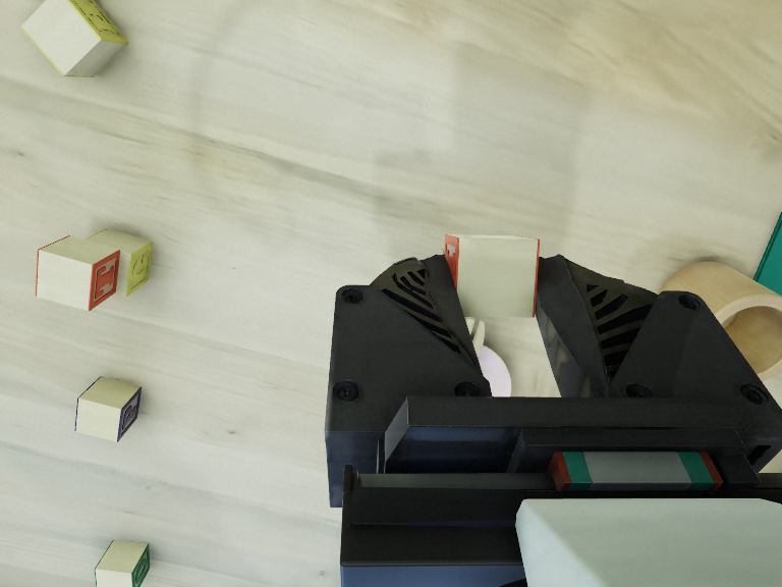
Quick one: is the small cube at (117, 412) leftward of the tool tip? Yes
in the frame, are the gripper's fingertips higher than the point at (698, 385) Yes.
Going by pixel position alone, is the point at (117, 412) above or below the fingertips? In the photo, the point at (117, 412) is below the fingertips.
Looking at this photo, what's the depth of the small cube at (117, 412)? 349 millimeters, roughly.
